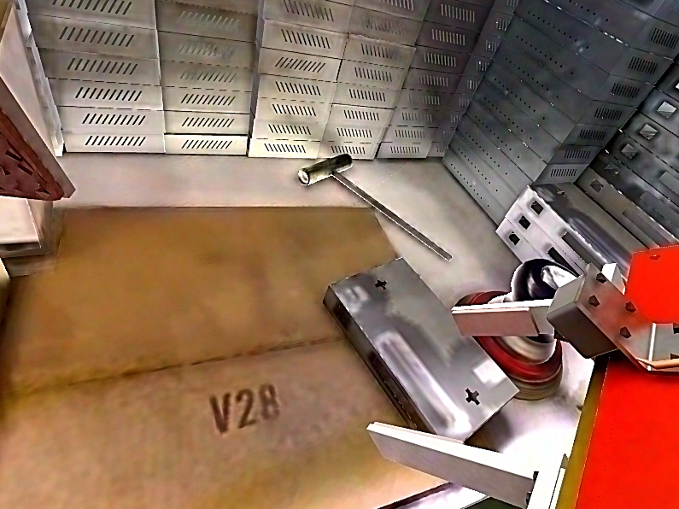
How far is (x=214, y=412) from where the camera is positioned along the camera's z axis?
29.2cm

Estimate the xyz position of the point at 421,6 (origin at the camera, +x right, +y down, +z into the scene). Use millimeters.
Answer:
(94, -283, 432)

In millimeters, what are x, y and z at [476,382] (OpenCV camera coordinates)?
(114, 105, 325)

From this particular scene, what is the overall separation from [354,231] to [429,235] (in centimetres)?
10.4

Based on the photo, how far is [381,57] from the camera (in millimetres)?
461

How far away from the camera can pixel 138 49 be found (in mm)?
380

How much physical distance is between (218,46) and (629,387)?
43.8cm

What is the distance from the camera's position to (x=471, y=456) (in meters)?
0.160

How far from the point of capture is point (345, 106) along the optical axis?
49.8 cm

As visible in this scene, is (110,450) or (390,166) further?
(390,166)

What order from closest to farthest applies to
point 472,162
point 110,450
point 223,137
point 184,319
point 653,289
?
point 653,289 → point 110,450 → point 184,319 → point 223,137 → point 472,162

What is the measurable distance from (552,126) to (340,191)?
10.60 inches

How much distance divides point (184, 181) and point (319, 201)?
152 millimetres

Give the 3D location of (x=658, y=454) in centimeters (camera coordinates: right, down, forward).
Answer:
(9.5, 5.9, 11.2)

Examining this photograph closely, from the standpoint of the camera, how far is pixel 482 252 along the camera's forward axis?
0.499 metres

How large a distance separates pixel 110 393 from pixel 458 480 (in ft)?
0.769

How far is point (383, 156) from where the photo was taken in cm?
59.2

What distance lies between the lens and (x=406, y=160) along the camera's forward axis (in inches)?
23.95

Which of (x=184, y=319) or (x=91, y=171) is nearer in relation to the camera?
(x=184, y=319)

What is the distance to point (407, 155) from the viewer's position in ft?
1.997

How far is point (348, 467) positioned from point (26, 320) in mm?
253

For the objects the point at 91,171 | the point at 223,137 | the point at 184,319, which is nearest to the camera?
the point at 184,319

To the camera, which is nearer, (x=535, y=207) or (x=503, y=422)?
(x=503, y=422)
